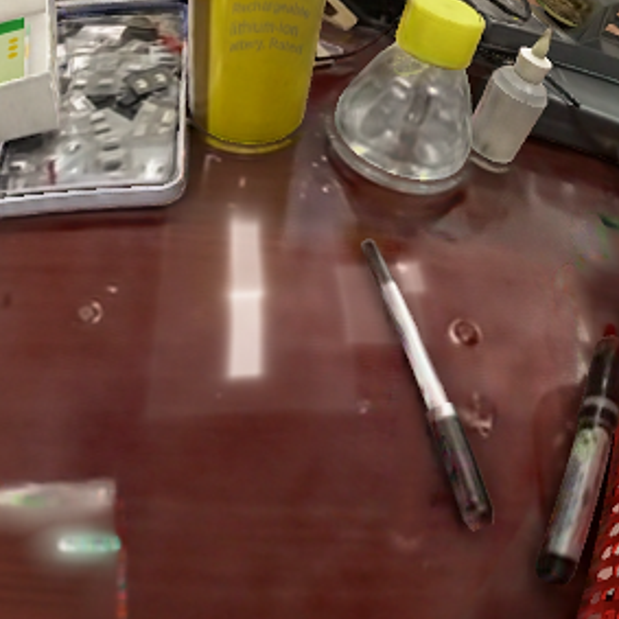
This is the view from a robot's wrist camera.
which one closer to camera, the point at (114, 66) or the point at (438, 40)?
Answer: the point at (438, 40)
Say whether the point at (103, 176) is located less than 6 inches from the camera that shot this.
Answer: no
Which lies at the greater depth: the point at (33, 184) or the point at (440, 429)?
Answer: the point at (33, 184)
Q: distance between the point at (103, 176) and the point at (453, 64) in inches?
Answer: 7.3 inches
